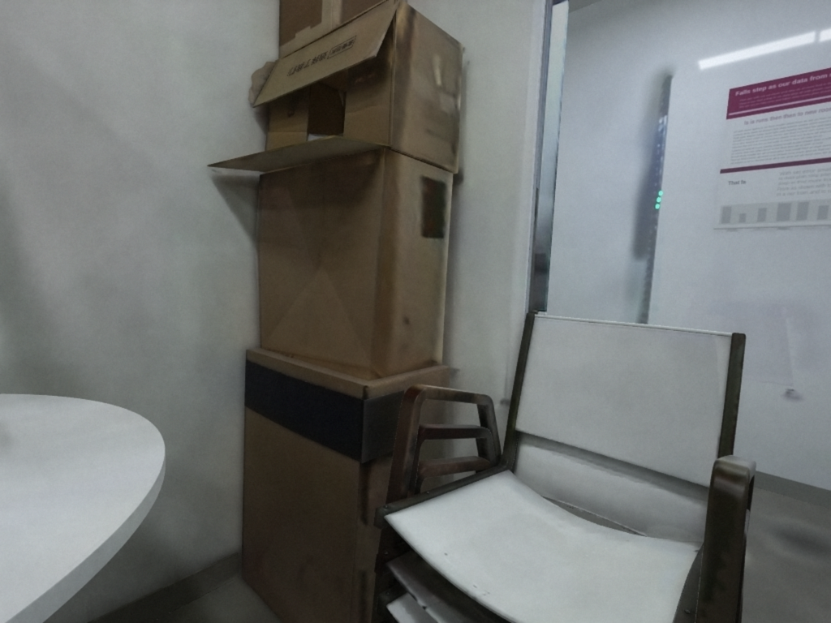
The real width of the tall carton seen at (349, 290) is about 59 centimetres.
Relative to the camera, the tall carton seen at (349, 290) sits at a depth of 106 centimetres.
